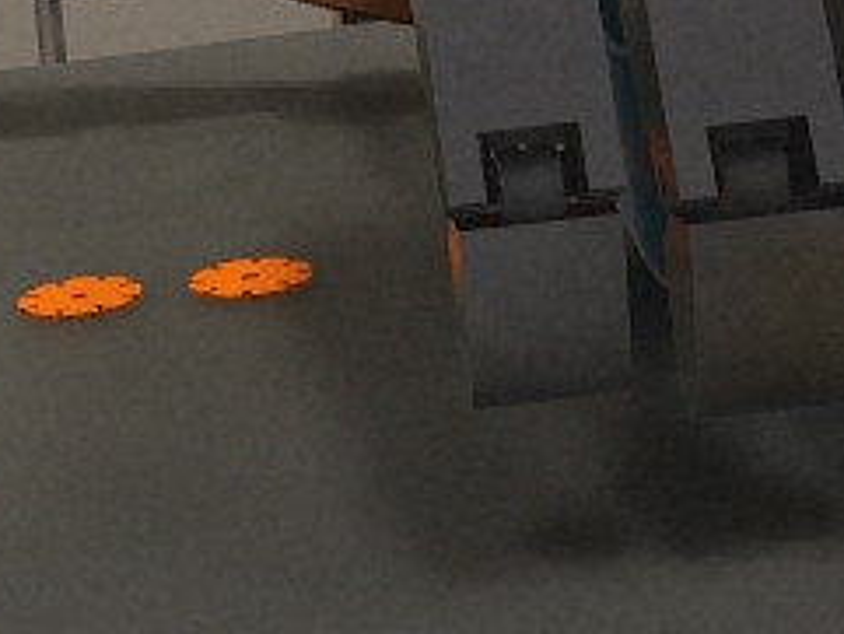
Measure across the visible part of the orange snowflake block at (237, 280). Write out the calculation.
Physical size: about 3.2 cm
Endpoints: (192, 280), (310, 280)
Apparent size = 310 - 192 = 118 px
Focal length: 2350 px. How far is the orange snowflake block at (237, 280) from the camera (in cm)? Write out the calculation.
Distance from the camera = focal length * physical size / apparent size = 2350 * 3.2 / 118 = 63.7 cm
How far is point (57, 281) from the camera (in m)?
0.63
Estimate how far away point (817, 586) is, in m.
0.40
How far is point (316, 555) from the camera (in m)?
0.43
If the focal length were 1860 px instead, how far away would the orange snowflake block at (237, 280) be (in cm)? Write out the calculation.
Distance from the camera = focal length * physical size / apparent size = 1860 * 3.2 / 118 = 50.4 cm
